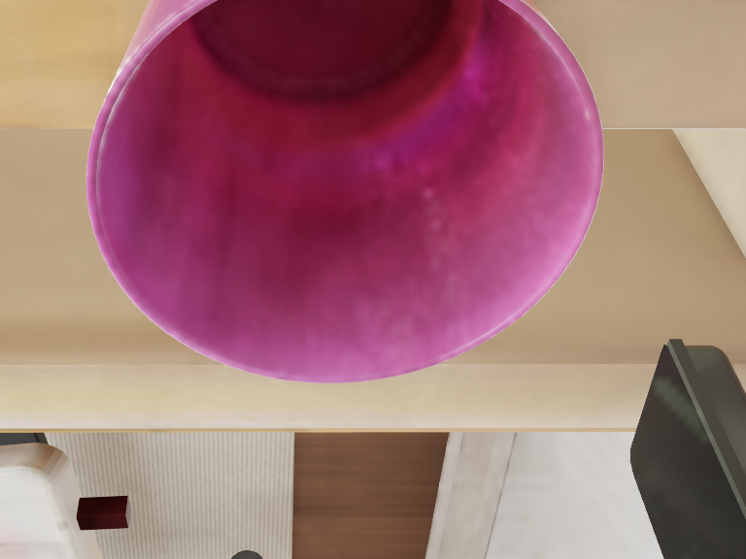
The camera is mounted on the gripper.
How far should the end effector advance along its axis to be level with the magenta cup at (x=433, y=229)? Give it in cm.
Answer:
~5.0 cm
How far away is the surface at (x=615, y=57) from the hand's fingertips? Give it in cm.
Answer:
~12.7 cm
In this image, is the surface at (x=183, y=349) less than 10 cm from the tips of the fingers? (yes/no)
Answer:
no
The surface at (x=468, y=329): nearer than 2 cm to the end effector's fingertips? (yes/no)
Answer:
no
Should the end effector go left or right so it's aligned with the magenta cup at (x=433, y=229)?
Answer:
right
